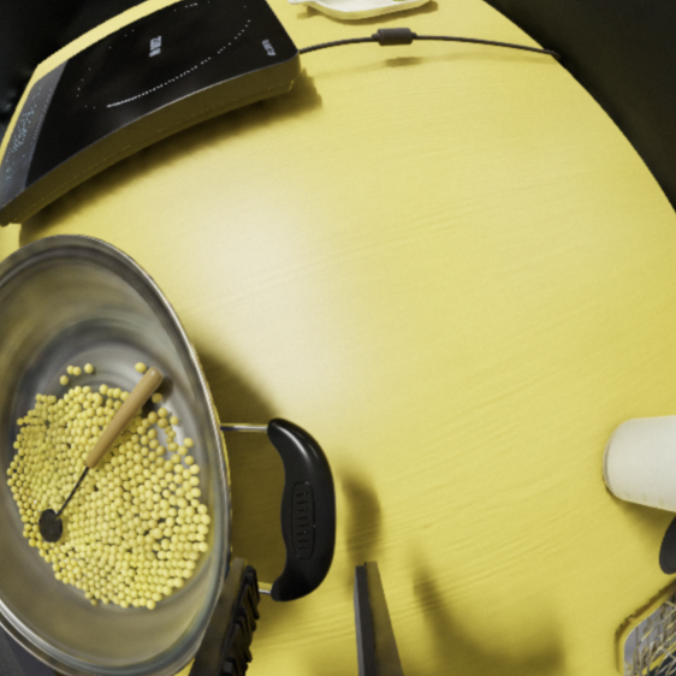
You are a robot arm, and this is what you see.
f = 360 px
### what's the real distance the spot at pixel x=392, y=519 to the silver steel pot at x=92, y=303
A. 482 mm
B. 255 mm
B

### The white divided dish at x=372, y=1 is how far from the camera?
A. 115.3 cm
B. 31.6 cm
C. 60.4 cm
B

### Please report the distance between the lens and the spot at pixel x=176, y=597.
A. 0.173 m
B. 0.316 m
A

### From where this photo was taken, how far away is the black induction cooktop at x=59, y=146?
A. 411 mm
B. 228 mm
B

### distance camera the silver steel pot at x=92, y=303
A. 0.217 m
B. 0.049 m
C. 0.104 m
A

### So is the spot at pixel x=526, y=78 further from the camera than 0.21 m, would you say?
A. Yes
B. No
A

